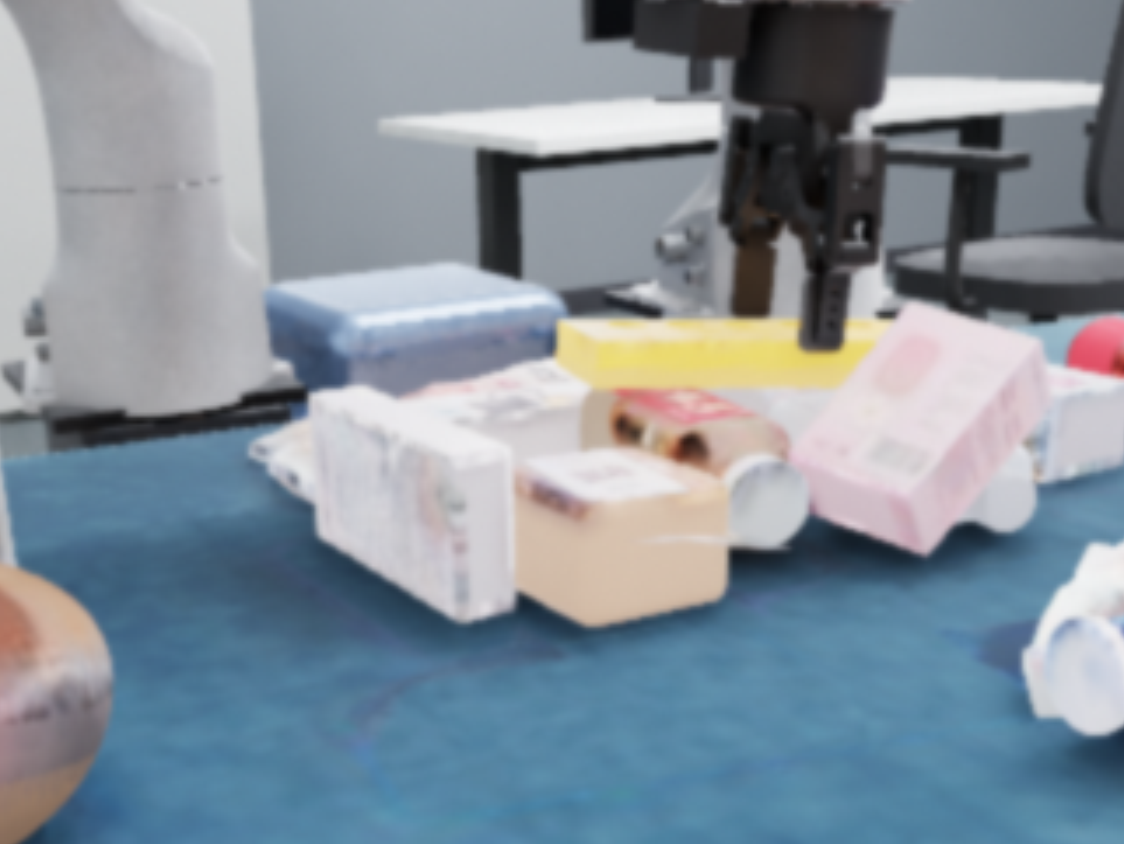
<question>If I'm looking through this camera, how far away is the white narrow box at column 418, row 513? (in centimeters) Round it.</question>
<answer>75 cm.</answer>
<question>I'd like to know the width of the pink small box at column 950, row 383. (in centimeters) Round it.</question>
<answer>11 cm.</answer>
